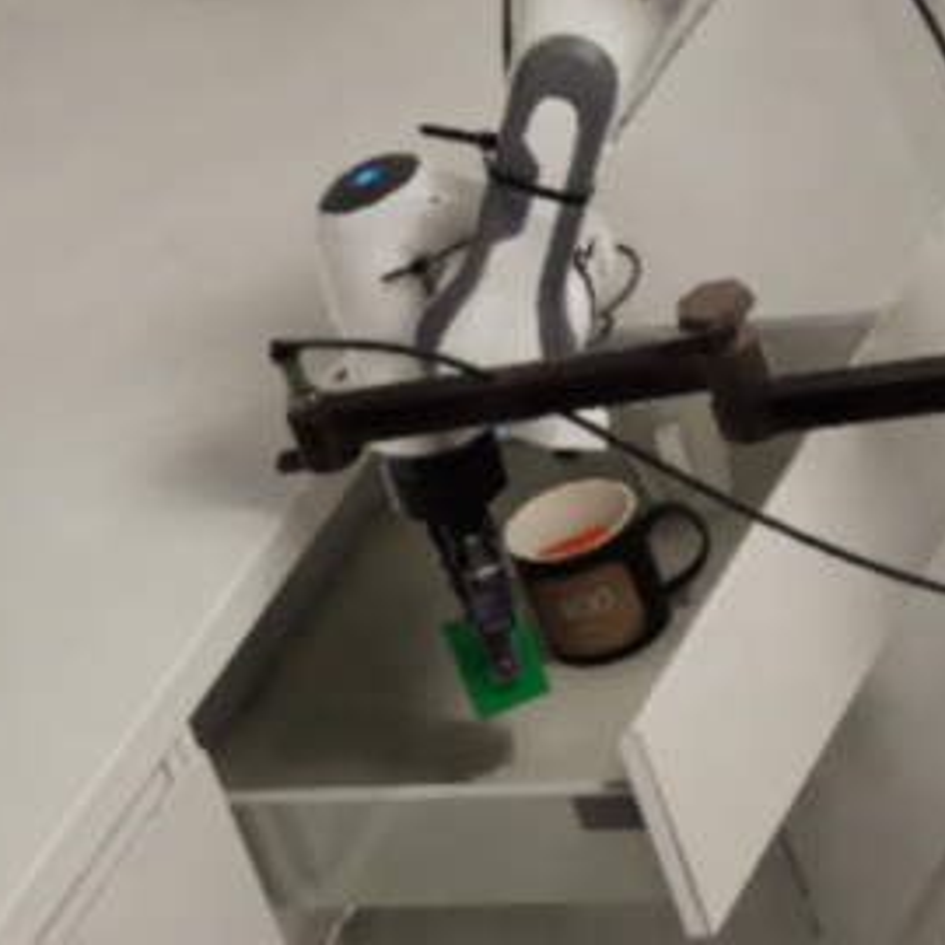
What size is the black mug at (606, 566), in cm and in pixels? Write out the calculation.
True span ≈ 12.6 cm
Endpoints: (528, 598), (706, 526)
Span in the image = √((706 - 528)² + (598 - 526)²) = 192 px
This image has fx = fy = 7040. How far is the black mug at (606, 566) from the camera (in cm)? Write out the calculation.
Distance from the camera = focal length × true span / span in the image = 7040 × 12.6 / 192 = 462.0 cm
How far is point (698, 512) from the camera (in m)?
4.608
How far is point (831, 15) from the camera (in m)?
5.238
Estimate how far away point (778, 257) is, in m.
5.144
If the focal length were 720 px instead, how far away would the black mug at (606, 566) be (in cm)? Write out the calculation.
Distance from the camera = focal length × true span / span in the image = 720 × 12.6 / 192 = 47.2 cm
